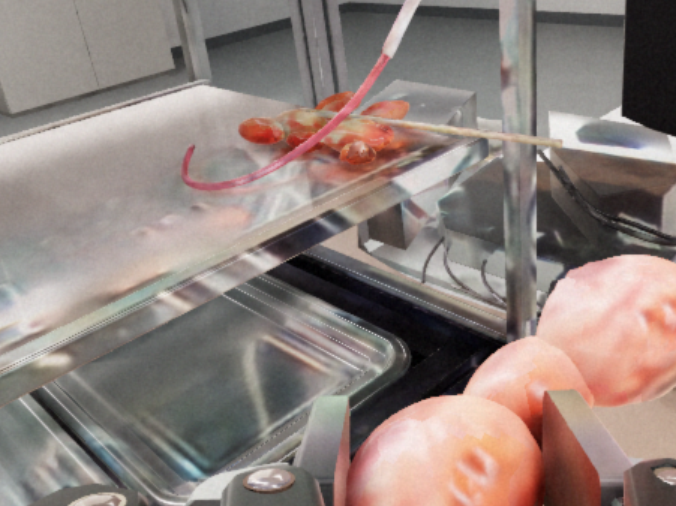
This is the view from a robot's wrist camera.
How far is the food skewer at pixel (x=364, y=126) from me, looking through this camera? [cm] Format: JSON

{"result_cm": 40.8}

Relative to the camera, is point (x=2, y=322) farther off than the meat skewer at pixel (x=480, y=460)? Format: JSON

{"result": true}

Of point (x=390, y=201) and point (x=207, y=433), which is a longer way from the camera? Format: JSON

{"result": "point (x=207, y=433)"}

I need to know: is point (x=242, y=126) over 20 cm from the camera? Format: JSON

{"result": true}

